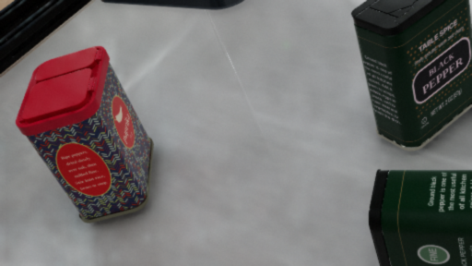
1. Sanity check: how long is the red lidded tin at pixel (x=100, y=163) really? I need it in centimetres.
10.3
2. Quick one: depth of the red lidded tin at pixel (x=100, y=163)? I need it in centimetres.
35.7
